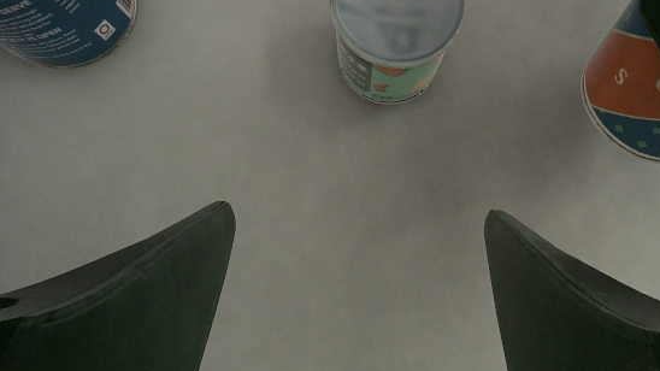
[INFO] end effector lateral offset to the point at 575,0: right: 13.8 cm
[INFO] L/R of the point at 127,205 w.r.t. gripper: left
